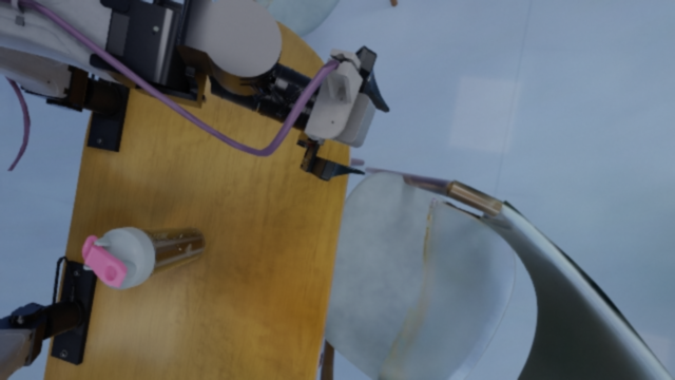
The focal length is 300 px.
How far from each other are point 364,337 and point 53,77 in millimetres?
762

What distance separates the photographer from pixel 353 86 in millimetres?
231

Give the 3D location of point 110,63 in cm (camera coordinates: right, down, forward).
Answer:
(-18.9, -10.5, 24.8)

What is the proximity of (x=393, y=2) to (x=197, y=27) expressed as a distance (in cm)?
122.0

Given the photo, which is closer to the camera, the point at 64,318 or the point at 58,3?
the point at 58,3

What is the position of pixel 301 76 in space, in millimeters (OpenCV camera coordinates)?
(-38, -118, 310)

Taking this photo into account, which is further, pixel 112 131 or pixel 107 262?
pixel 112 131

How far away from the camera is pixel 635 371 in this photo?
353mm

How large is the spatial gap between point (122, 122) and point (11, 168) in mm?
194

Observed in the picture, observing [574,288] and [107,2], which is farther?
[574,288]

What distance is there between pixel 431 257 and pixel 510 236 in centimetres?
19.7

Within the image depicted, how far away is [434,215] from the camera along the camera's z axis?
68.3 centimetres

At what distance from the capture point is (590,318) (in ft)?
1.371

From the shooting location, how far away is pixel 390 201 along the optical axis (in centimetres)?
70.4

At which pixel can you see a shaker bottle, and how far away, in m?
[177,249], 0.506 m

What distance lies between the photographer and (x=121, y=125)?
0.634 m

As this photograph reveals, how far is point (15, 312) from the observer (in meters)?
0.527

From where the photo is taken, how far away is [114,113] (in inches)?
24.70
